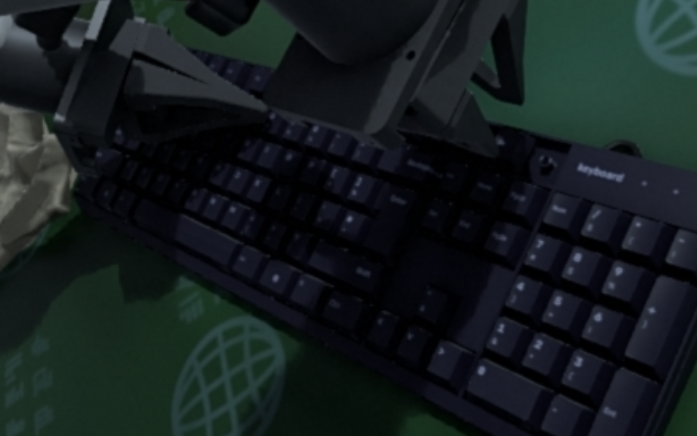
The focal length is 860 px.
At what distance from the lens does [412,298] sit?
1.324ft

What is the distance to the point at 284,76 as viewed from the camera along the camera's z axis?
0.330 metres

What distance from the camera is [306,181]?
46.7 centimetres

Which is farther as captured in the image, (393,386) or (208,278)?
(208,278)

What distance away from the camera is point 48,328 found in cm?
58.7

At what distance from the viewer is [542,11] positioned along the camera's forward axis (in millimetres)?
448

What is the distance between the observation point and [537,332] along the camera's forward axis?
0.365m

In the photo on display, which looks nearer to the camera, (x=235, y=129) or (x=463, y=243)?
(x=463, y=243)

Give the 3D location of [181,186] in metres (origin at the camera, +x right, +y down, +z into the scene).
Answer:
(-0.102, -0.019, 0.531)

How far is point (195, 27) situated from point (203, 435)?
30.5 centimetres

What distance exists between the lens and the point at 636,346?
327 mm

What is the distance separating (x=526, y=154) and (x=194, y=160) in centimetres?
22.7

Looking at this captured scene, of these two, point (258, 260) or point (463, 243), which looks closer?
point (463, 243)

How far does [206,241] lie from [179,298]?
47 mm

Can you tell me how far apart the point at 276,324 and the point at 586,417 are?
7.49 inches

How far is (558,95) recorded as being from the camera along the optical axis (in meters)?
0.420

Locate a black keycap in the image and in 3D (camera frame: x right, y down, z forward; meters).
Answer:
[515, 146], at (0.076, -0.032, 0.392)

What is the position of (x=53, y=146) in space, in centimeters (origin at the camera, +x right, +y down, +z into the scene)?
(-21.3, -5.2, 63.2)
